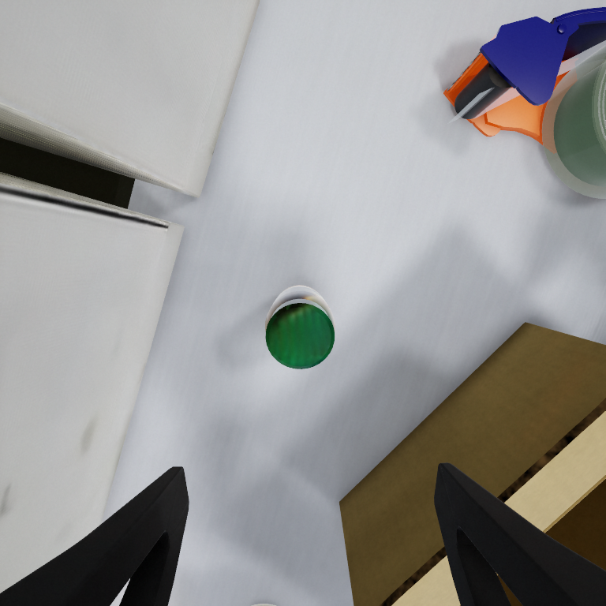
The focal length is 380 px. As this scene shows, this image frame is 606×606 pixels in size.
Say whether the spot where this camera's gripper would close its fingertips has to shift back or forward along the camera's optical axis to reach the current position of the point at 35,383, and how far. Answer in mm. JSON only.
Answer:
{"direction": "forward", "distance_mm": 55}

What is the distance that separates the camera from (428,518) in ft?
0.69

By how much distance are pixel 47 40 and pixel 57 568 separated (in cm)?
12.9

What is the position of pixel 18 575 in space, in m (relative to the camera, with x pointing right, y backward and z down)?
(-0.144, -0.192, 0.138)

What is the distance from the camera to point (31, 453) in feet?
0.56

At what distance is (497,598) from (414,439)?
0.20m

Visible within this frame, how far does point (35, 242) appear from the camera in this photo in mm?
134

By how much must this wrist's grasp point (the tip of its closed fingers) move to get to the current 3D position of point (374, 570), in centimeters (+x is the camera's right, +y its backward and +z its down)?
(3.8, -11.0, 10.1)

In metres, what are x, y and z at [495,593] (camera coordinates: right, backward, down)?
(0.041, -0.081, 0.062)

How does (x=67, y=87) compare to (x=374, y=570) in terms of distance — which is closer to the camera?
(x=67, y=87)

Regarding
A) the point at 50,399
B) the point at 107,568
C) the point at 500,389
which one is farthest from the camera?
the point at 500,389

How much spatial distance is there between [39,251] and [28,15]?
7.2cm

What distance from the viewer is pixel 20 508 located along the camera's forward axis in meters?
0.17

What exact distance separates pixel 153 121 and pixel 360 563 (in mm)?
264

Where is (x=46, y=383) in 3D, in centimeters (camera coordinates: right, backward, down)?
(-11.1, -16.5, 3.5)

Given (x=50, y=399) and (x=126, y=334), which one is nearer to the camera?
(x=50, y=399)

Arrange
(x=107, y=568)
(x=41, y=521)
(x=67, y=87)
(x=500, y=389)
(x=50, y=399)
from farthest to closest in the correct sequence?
(x=500, y=389)
(x=41, y=521)
(x=50, y=399)
(x=67, y=87)
(x=107, y=568)

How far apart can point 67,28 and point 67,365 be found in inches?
5.27

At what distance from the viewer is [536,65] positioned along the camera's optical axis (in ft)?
0.67

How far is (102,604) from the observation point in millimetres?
63

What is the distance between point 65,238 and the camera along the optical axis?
149mm

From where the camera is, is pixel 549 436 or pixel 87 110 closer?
pixel 87 110

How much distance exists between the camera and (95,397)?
0.21m

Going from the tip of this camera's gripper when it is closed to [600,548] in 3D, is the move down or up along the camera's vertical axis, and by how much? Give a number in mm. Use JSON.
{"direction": "down", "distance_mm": 100}

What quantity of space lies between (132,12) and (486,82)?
0.598 ft

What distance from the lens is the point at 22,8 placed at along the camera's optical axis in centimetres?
9.7

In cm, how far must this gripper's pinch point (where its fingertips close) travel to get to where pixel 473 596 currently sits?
4.3
